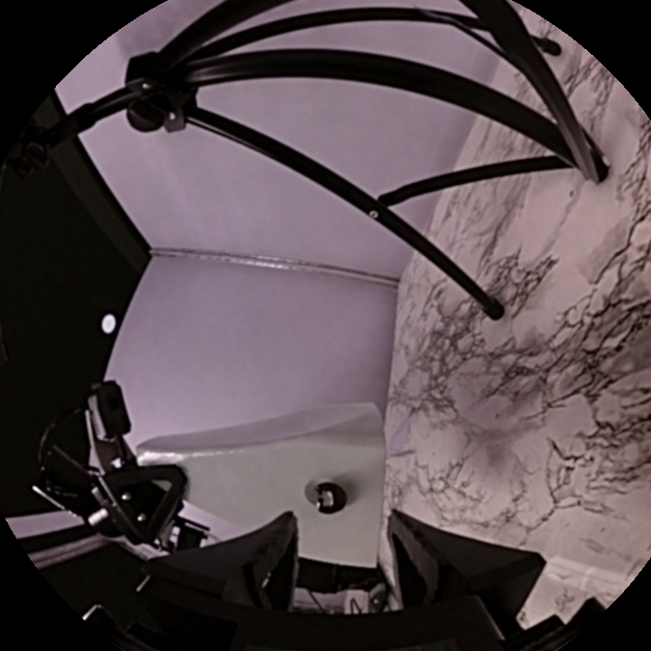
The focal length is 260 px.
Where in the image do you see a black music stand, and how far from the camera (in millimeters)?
[165, 98], 88 millimeters

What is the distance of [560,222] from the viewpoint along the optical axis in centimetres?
13.3

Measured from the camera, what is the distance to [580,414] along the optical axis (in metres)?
0.098

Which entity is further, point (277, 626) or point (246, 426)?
point (246, 426)

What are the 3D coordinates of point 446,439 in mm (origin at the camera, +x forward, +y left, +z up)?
(276, -148, -140)

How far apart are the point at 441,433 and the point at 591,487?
231 mm

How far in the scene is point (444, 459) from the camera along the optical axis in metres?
0.265

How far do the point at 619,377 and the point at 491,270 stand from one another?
195mm

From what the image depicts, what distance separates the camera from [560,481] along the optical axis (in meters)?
0.094

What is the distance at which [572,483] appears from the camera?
84 mm

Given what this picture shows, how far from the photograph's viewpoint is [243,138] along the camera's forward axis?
0.409ft

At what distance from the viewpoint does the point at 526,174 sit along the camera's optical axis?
0.574 feet

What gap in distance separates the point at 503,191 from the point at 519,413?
0.238 meters

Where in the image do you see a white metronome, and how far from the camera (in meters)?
(301,455), 0.134 meters

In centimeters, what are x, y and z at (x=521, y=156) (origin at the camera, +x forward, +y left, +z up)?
(17.9, -20.0, 18.2)

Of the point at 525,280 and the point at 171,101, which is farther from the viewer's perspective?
the point at 525,280

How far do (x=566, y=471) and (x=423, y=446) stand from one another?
0.264 meters

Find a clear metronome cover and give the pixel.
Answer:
(399, 448)

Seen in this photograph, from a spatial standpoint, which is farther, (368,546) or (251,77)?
(368,546)

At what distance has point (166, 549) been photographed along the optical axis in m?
0.306
